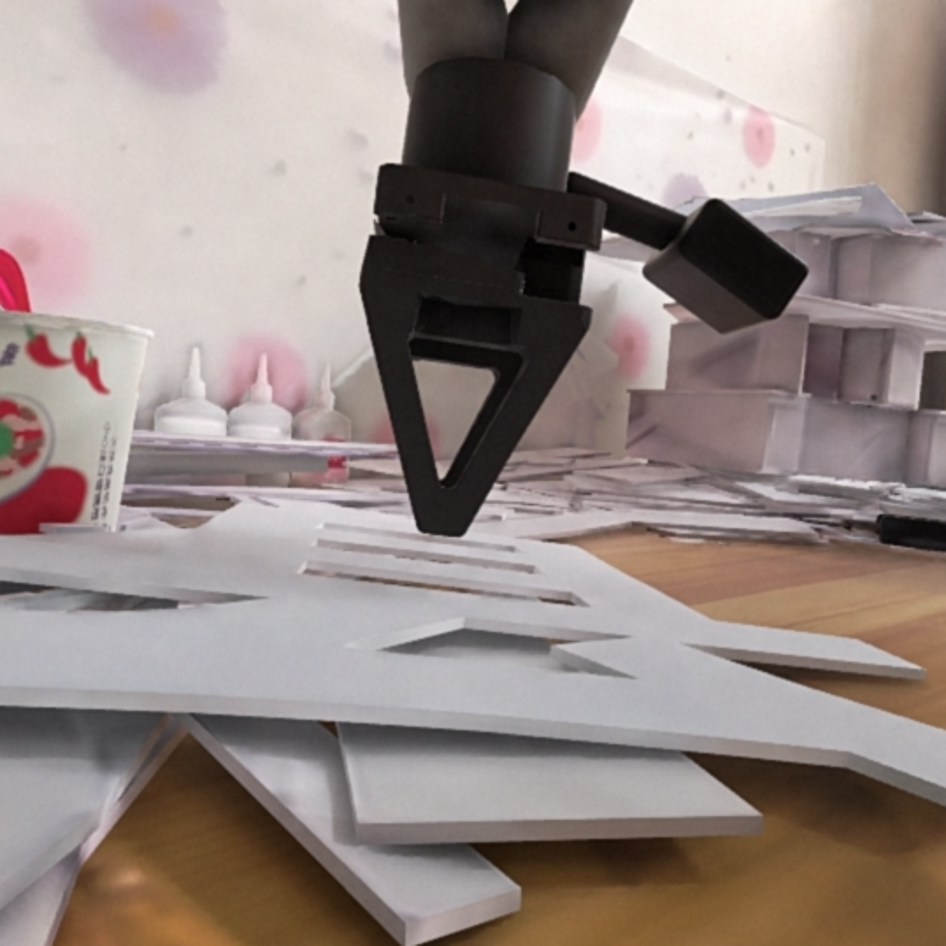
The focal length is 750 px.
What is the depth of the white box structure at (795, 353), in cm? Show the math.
True size ≈ 6.1 cm
Endpoints: (792, 392), (799, 314)
Size in the image = √((799 - 792)² + (392 - 314)²) = 78 px
Depth = focal length × true size / size in the image = 750 × 6.1 / 78 = 58.7 cm
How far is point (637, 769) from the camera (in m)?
0.127
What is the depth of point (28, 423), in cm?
26.1
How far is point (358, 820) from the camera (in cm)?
10.2
